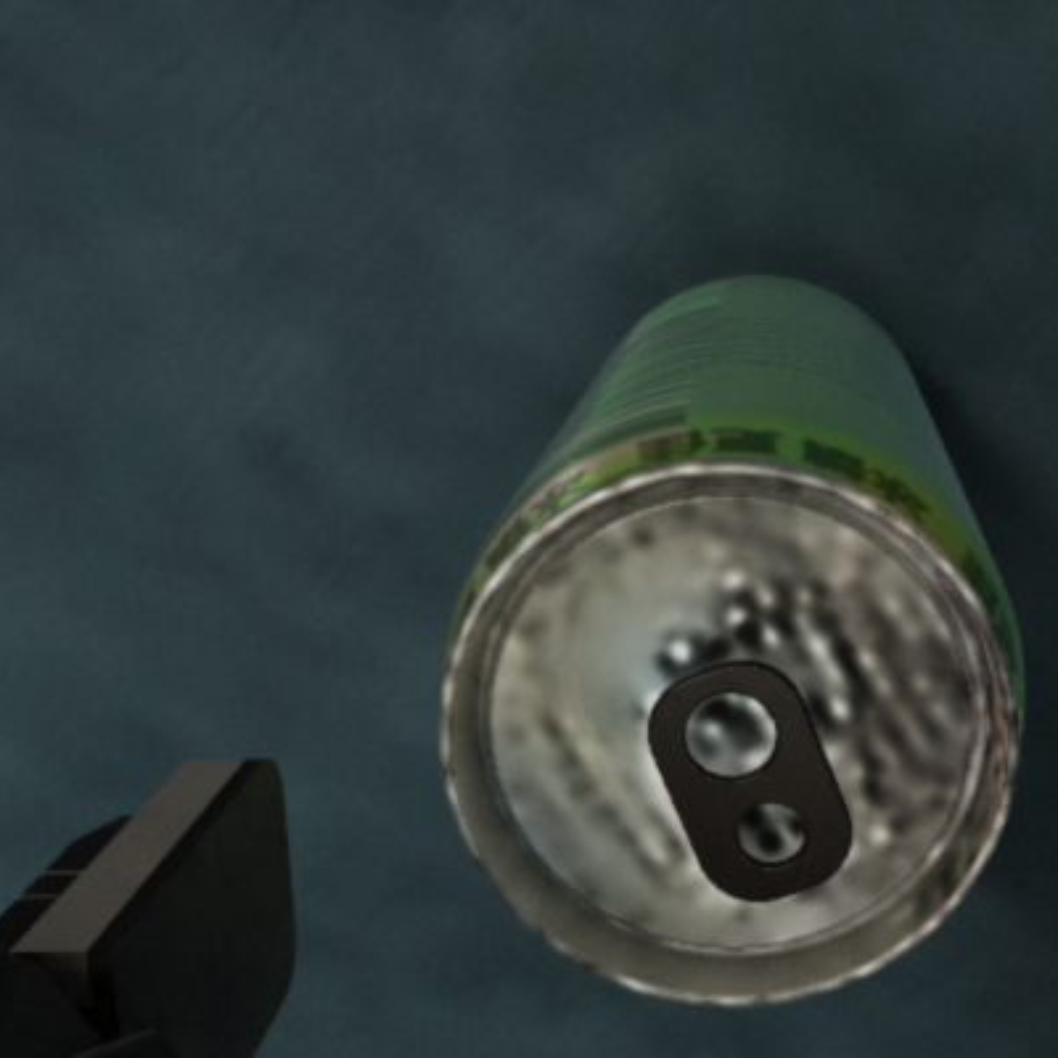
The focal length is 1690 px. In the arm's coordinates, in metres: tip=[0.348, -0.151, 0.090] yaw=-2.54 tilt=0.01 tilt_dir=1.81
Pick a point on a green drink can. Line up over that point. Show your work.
Green drink can: at (749, 540)
Where the gripper would land: (779, 791)
Error right in the image ≈ -0.003 m
Error up in the image ≈ 0.024 m
Image right, in the arm's axes = (cos(yaw), sin(yaw)) = (cos(-2.54), sin(-2.54)) = (-0.824, -0.566)
Image up, in the arm's axes = (-sin(yaw), cos(yaw)) = (0.566, -0.824)
Move = error right × image right + error up × image up = -0.003 × (-0.824, -0.566) + 0.024 × (0.566, -0.824) = (0.016, -0.018) m
Goal = tip + move = (0.348, -0.151) + (0.016, -0.018) = (0.364, -0.169) m
Length of the move = √(0.016² + (-0.018)²) = 0.024 m
Lined up before the move (within 0.02 m)? 0.024 ≥ 0.02, so no
